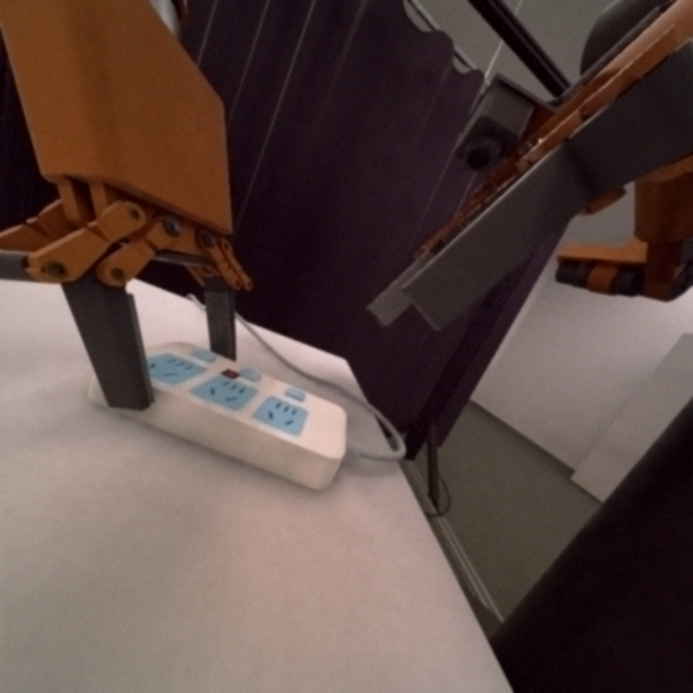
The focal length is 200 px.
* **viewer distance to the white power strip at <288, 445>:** 124mm
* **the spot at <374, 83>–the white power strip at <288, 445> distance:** 1634mm
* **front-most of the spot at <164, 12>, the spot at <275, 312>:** the spot at <164, 12>
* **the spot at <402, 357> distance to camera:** 1416mm
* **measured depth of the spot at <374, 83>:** 998mm
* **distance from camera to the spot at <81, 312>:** 94mm
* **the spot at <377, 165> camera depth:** 1063mm
